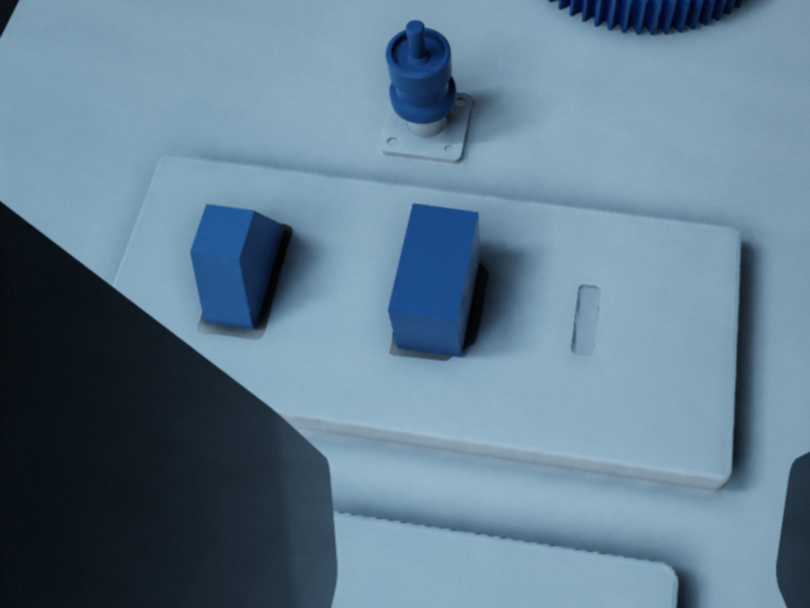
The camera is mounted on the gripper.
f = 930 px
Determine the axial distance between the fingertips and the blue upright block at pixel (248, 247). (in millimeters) 89mm.
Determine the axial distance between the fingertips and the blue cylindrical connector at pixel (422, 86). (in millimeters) 117mm.
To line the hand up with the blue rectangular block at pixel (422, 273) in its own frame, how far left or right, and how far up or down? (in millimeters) 17mm to the left, 13mm down.
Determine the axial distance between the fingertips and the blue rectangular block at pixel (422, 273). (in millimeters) 83mm.
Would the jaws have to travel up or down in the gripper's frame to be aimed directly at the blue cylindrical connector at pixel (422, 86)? Up.
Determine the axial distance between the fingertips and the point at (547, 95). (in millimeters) 143mm.
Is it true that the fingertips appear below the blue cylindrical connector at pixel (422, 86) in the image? Yes.
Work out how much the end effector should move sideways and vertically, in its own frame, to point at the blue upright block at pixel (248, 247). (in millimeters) 48mm to the left, 10mm down.
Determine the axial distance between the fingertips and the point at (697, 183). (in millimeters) 125mm.
